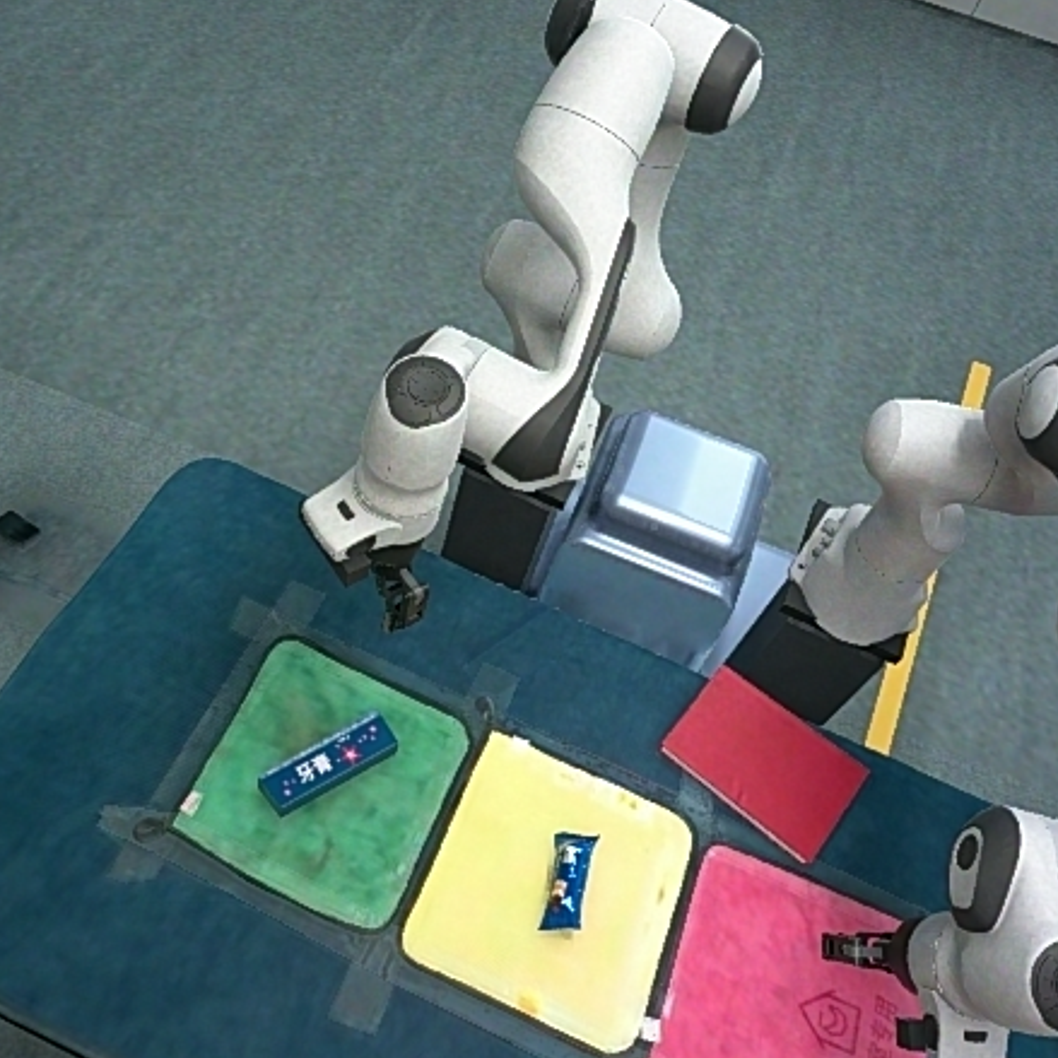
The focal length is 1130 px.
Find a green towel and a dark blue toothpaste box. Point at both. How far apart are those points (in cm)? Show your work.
Green towel: at (309, 707), depth ≈ 139.1 cm
Dark blue toothpaste box: at (326, 755), depth ≈ 132.0 cm
Offset in the image plane ≈ 5.1 cm
Depth offset = 139.1 - 132.0 = 7.1 cm
Distance = sqrt(offset in the image plane^2 + depth offset^2) = sqrt(5.1^2 + 7.1^2) = 8.7 cm
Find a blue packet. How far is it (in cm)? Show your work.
Pixel: (562, 868)
Opposite edges: (560, 929), (577, 834)
Size in the image = sqrt((577 - 560)^2 + (929 - 834)^2) = 97 px
Physical size ≈ 10.7 cm
Depth = focal length * physical size / size in the image = 1130 * 10.7 / 97 = 124.6 cm
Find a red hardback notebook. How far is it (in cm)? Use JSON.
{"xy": [755, 733], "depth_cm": 143.4}
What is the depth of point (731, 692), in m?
1.464
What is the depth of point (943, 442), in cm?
125.4
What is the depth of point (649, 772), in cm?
140.5
